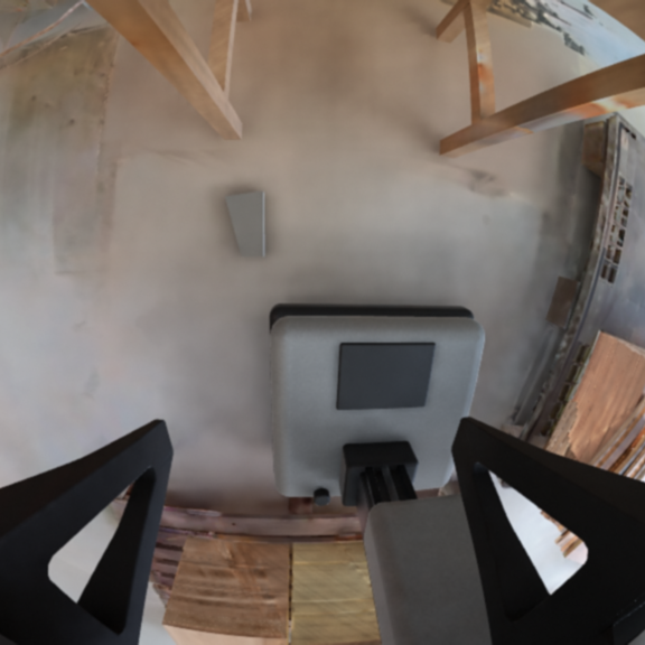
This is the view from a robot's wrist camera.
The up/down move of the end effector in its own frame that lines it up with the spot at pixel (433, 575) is 30.4 cm down.
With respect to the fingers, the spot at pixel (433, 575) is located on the right.
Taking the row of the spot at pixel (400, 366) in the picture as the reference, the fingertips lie below it.
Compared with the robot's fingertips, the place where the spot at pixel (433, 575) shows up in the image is lower.
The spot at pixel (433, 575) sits 29.0 cm from the camera.
